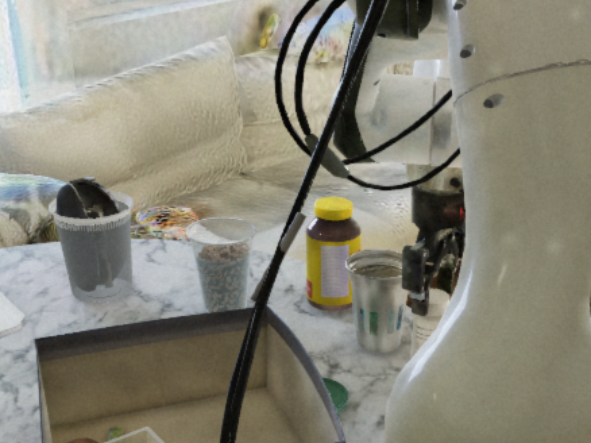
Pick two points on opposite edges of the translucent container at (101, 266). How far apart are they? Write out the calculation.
Real size ≈ 9.4 cm
Edges: (63, 253), (130, 242)
Size in pixels = √((130 - 63)² + (253 - 242)²) = 68 px
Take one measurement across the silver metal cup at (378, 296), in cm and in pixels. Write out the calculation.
Real size ≈ 14.6 cm
Edges: (372, 248), (386, 352)
Size in pixels = √((386 - 372)² + (352 - 248)²) = 105 px
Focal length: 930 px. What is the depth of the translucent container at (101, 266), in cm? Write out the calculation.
Distance = focal length × real size / size in pixels = 930 × 9.4 / 68 = 128.6 cm
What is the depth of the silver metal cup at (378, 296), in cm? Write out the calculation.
Distance = focal length × real size / size in pixels = 930 × 14.6 / 105 = 129.3 cm
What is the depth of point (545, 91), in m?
0.512
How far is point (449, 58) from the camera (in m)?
0.563
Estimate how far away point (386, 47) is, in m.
0.850
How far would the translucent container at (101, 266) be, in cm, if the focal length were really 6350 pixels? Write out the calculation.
Distance = focal length × real size / size in pixels = 6350 × 9.4 / 68 = 877.8 cm
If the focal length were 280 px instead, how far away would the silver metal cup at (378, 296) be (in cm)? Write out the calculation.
Distance = focal length × real size / size in pixels = 280 × 14.6 / 105 = 38.9 cm
